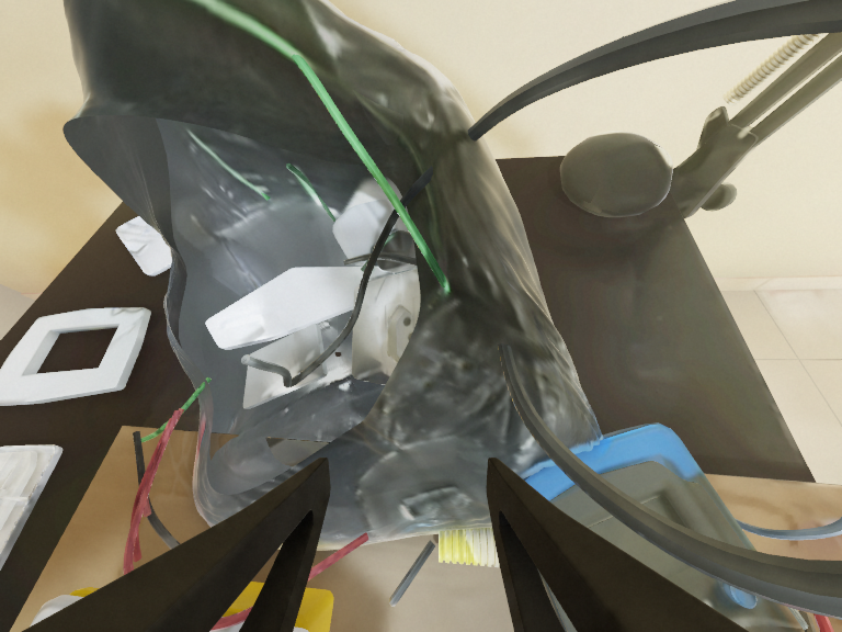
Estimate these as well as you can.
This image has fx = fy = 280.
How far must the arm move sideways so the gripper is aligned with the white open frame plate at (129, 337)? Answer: 24.8 cm to the left
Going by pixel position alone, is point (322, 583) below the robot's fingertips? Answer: yes
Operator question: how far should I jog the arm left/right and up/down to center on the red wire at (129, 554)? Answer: 12.6 cm to the left; 5.9 cm down
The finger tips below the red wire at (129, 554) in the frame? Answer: no
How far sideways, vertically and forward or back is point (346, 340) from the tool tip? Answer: 5.6 cm to the left; 0.3 cm up; 13.6 cm forward
